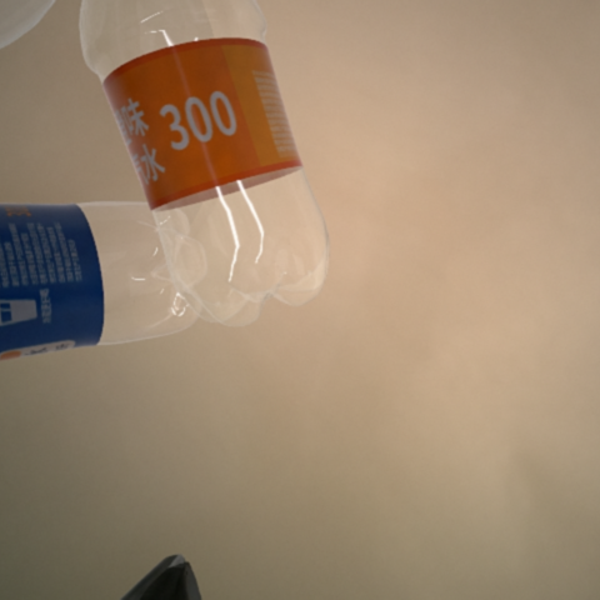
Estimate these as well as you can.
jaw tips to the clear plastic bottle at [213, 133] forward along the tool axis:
0.100 m
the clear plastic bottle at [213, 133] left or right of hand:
left
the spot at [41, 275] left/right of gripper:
left
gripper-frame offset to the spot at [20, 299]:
left: 0.124 m / up: 0.016 m / forward: 0.087 m
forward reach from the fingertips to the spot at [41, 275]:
0.094 m
